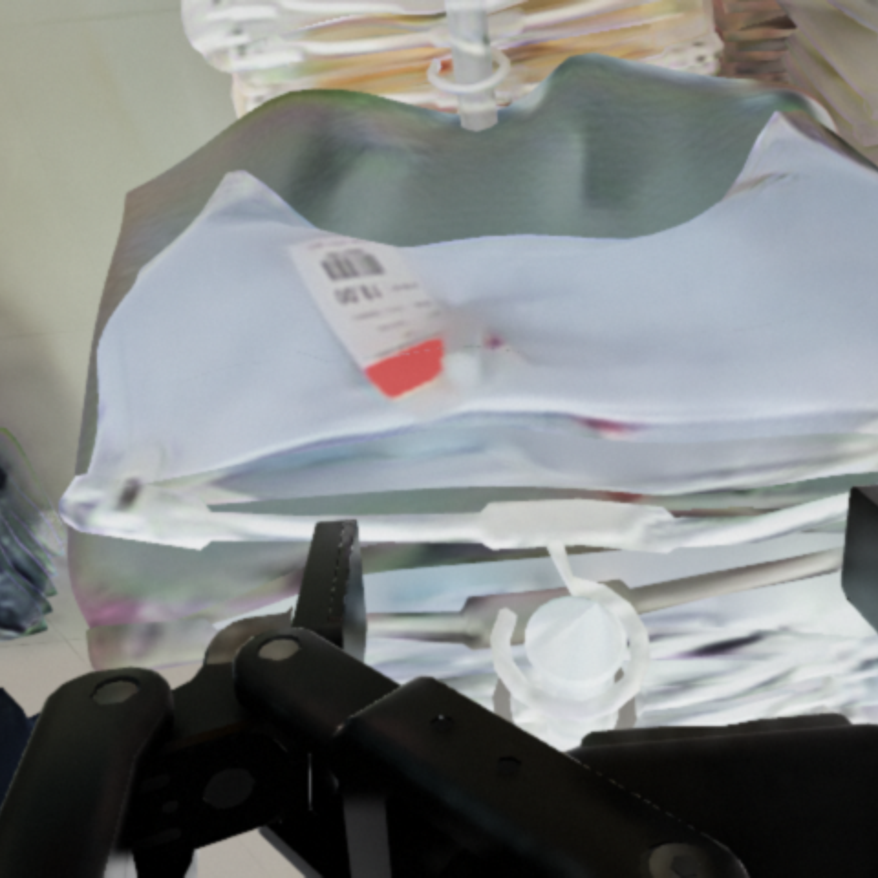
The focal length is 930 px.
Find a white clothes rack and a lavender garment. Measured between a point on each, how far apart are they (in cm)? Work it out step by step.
White clothes rack: at (582, 659), depth: about 23.0 cm
Lavender garment: at (617, 359), depth: about 30.6 cm
Offset in the image plane: about 8.4 cm
Depth offset = 30.6 - 23.0 = 7.6 cm
Total distance = sqrt(offset in the image plane^2 + depth offset^2) = sqrt(8.4^2 + 7.6^2) = 11.3 cm
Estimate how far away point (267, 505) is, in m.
0.329
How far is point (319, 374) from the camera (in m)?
0.294
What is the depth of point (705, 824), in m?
0.087
